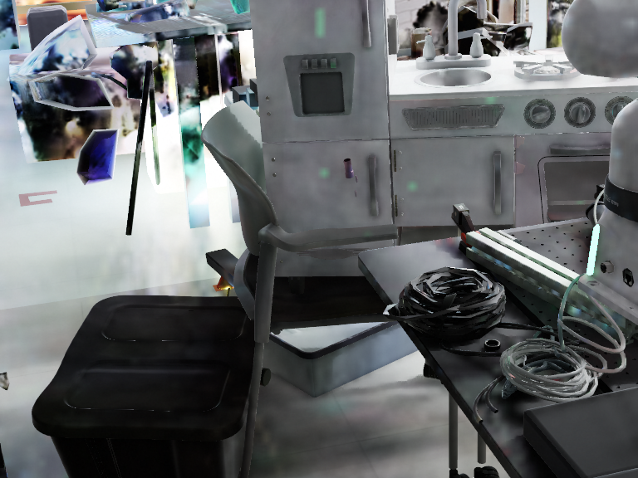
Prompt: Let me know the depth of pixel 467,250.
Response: approx. 1.55 m

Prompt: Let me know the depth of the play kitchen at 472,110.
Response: approx. 1.97 m

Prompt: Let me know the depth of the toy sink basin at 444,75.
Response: approx. 2.13 m

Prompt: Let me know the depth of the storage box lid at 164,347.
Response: approx. 2.33 m

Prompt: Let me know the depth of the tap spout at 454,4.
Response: approx. 2.12 m

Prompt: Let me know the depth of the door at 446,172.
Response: approx. 2.02 m

